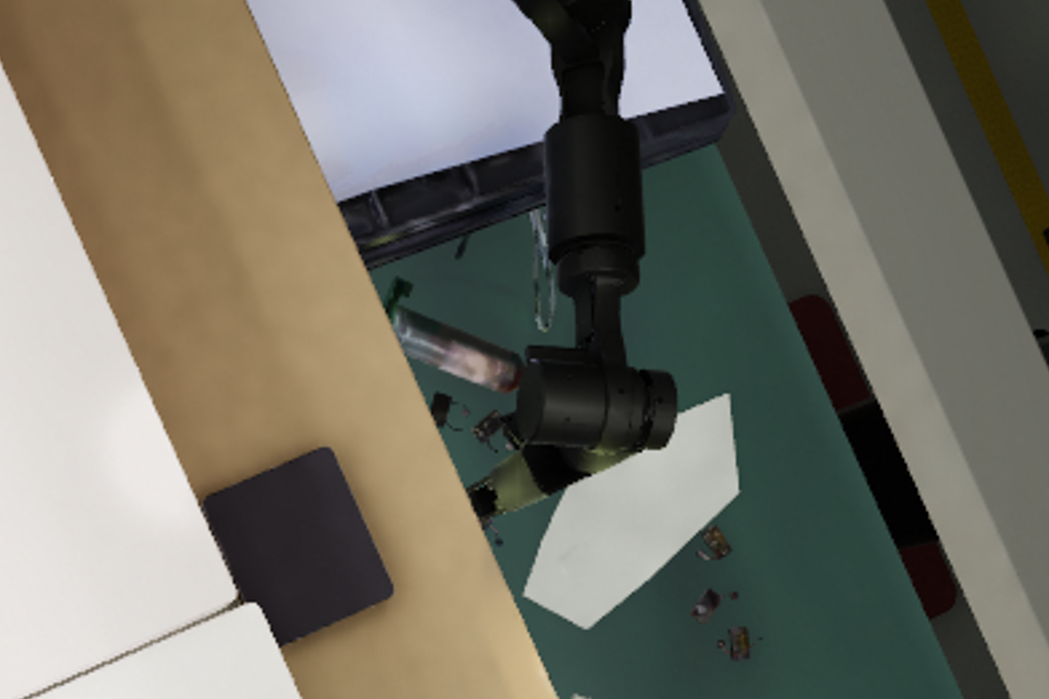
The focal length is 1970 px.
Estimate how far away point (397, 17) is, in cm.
162.1
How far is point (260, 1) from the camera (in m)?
1.599
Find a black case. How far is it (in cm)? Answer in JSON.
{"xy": [268, 523], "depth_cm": 120.7}
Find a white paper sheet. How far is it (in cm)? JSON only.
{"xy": [632, 512], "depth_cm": 183.7}
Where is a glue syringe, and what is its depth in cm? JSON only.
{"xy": [461, 352], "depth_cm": 177.9}
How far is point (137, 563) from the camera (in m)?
1.130
